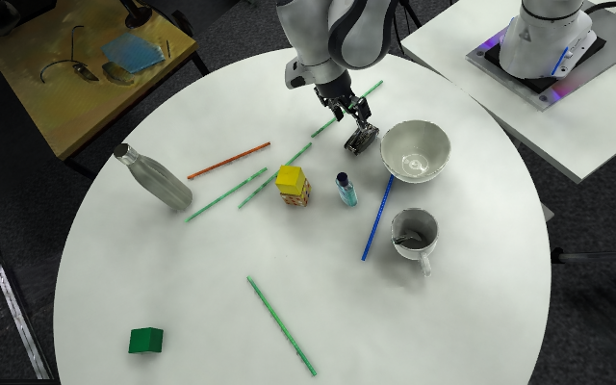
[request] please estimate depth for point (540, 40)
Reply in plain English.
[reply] 82 cm or so.
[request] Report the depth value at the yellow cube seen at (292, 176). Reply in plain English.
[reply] Looks like 85 cm.
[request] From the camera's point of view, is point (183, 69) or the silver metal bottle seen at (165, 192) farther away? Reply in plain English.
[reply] Farther: point (183, 69)
